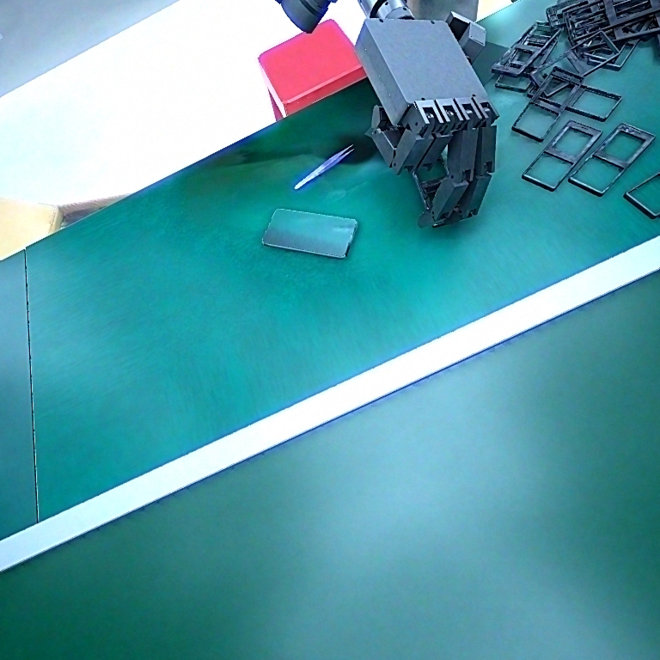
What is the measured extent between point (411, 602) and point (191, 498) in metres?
0.299

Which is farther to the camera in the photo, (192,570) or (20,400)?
(20,400)

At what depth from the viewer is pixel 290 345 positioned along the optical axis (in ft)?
1.846

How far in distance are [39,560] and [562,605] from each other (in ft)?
2.135

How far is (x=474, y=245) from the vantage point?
0.558 metres

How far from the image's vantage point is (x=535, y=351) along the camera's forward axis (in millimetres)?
489

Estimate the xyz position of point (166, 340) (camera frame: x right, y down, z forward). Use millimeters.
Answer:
(-260, 17, 614)

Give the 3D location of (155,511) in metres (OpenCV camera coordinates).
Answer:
(-0.234, 0.244, 0.519)

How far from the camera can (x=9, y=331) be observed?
69.6 cm

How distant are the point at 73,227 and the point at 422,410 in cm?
74.4

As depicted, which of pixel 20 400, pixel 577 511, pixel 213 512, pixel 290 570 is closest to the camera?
pixel 577 511

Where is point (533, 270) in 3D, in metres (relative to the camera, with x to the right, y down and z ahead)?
(0.276, -0.081, 0.525)

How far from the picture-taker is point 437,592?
41.9cm

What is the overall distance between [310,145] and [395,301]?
0.354 metres

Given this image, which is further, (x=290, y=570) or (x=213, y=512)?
(x=213, y=512)

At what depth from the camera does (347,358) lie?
536 millimetres

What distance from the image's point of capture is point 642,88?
0.593 meters

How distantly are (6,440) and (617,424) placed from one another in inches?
33.80

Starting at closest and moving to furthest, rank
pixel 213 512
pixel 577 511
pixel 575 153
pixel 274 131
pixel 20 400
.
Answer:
pixel 577 511 < pixel 213 512 < pixel 575 153 < pixel 20 400 < pixel 274 131

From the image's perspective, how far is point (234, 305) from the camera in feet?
2.003

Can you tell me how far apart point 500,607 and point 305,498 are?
237 mm

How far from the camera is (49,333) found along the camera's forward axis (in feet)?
2.210

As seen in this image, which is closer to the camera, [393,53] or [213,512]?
[393,53]
